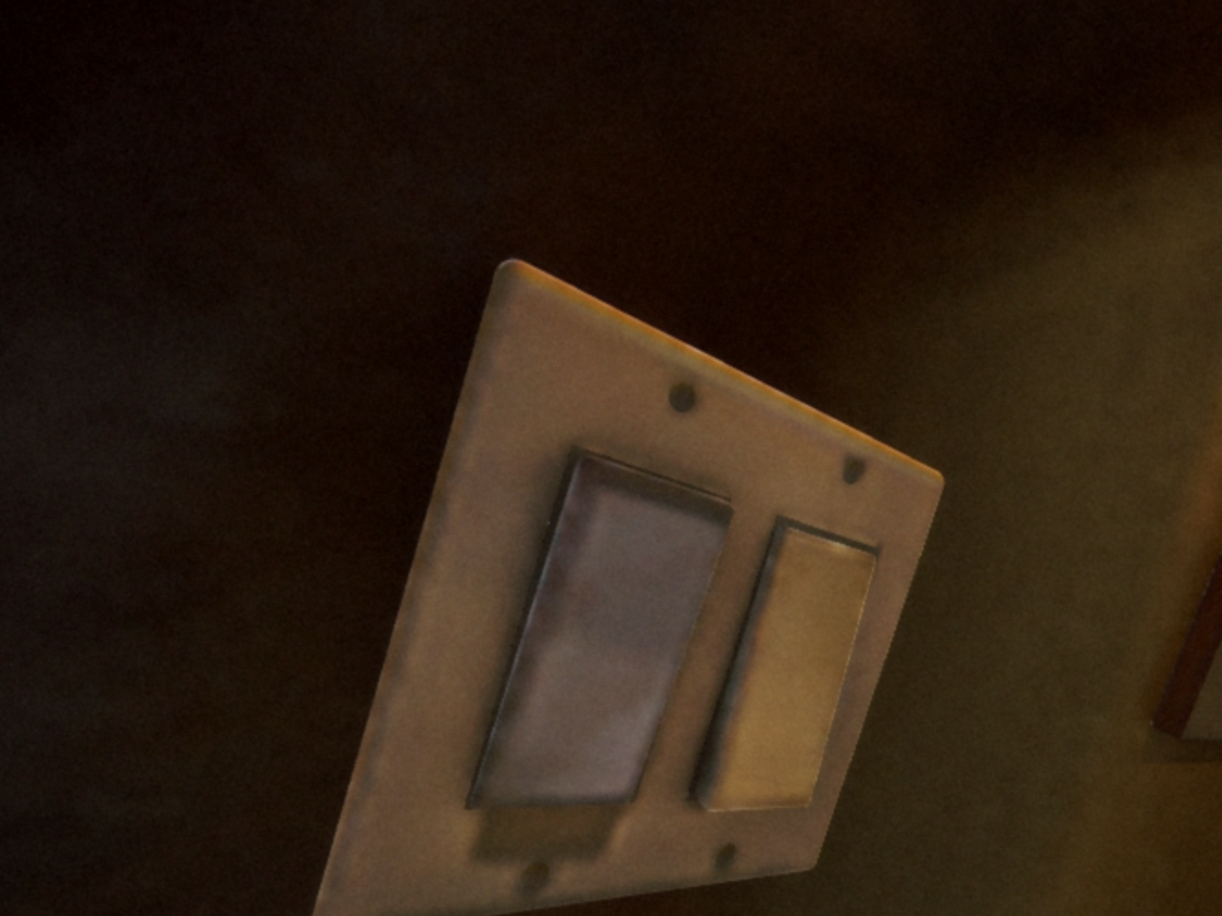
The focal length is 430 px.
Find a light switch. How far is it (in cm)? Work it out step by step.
Pixel: (607, 658)
Edges: (549, 806), (658, 478)
Size in pixels = √((658 - 549)² + (806 - 478)²) = 346 px
Actual size ≈ 6.2 cm
Depth = focal length · actual size / size in pixels = 430 · 6.2 / 346 = 7.7 cm
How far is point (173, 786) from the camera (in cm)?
6.4
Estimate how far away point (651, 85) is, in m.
0.07
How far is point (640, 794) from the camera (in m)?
0.09
